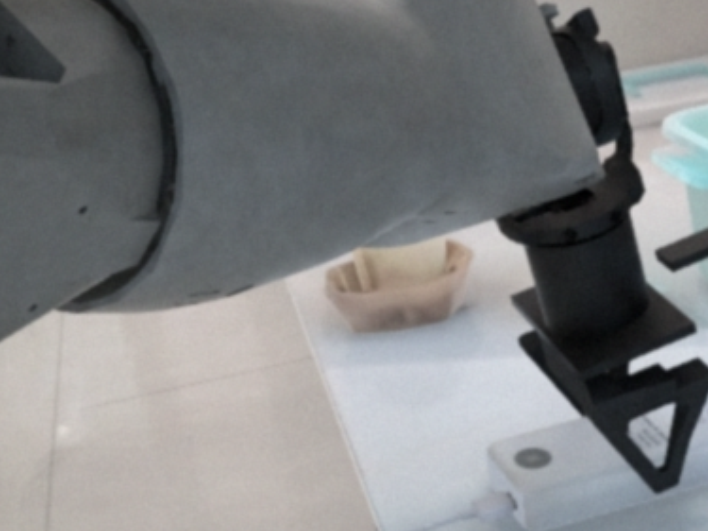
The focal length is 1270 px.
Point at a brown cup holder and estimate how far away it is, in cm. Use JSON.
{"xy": [435, 305], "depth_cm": 93.6}
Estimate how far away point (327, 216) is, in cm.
38.5
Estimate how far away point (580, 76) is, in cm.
59.1
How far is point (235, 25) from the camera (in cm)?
34.3
